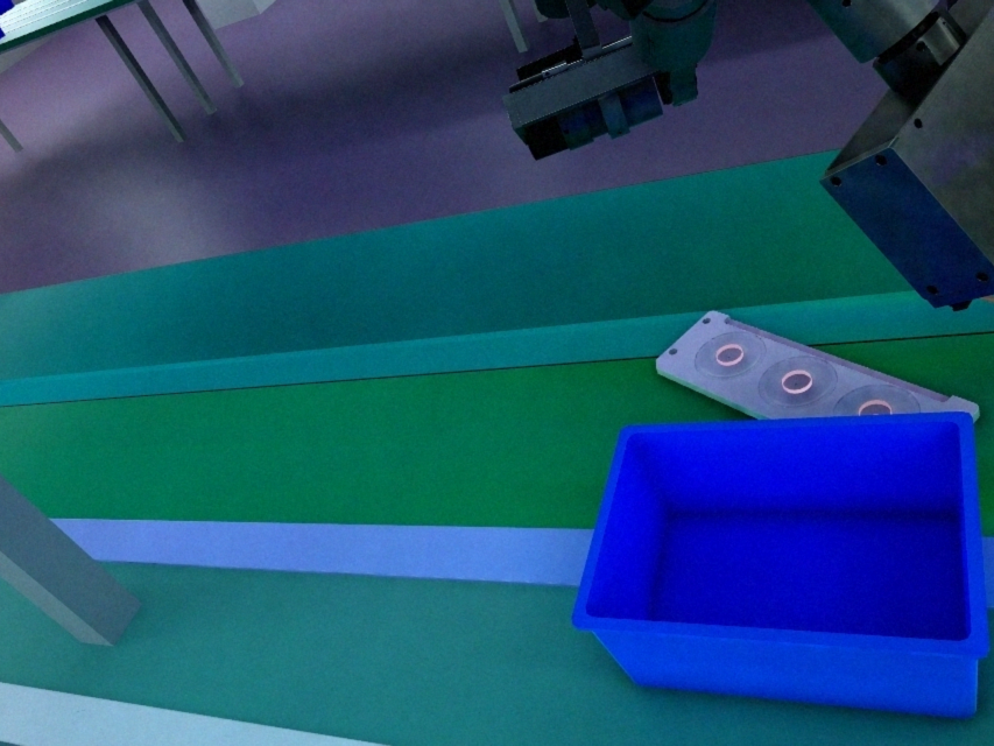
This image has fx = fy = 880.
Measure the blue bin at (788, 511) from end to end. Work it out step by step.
Real size ≈ 19.4 cm
Edge pixels: (595, 527), (983, 567)
Apparent size = √((983 − 595)² + (567 − 527)²) = 390 px
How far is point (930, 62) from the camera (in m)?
0.38
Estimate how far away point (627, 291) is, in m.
0.80
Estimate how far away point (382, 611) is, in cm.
62.3
